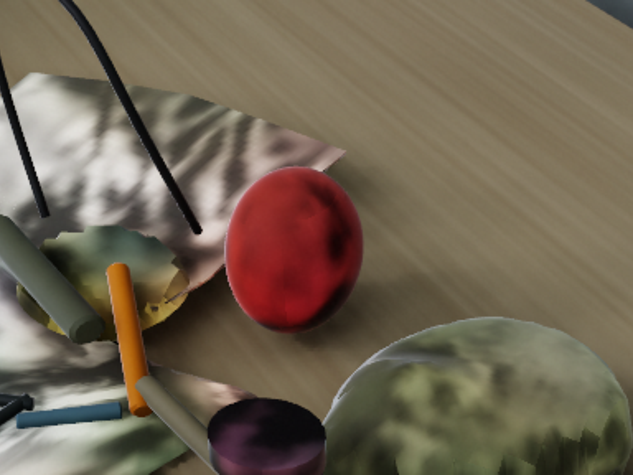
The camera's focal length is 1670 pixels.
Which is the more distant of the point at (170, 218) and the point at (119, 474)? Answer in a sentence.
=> It would be the point at (170, 218).
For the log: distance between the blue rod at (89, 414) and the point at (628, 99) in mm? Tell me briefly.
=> Just about 332 mm.
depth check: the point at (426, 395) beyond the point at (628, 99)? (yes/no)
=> no
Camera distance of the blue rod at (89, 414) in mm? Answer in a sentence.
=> The camera is 593 mm from the blue rod at (89, 414).
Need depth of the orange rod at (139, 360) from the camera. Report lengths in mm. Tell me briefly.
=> Around 603 mm.
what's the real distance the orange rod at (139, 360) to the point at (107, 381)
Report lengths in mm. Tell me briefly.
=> roughly 19 mm
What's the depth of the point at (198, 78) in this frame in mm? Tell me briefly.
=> Depth: 825 mm.
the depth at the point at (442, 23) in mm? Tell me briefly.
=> Somewhere near 871 mm.
